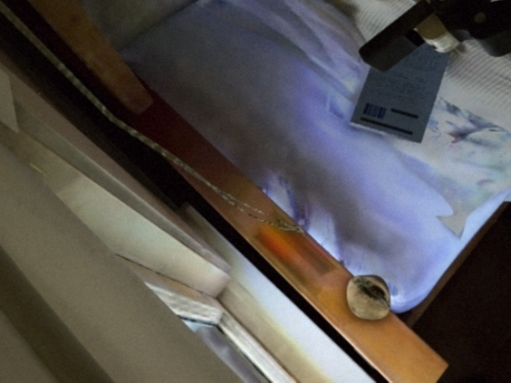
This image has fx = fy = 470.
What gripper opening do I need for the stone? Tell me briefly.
About 5.4 cm across.
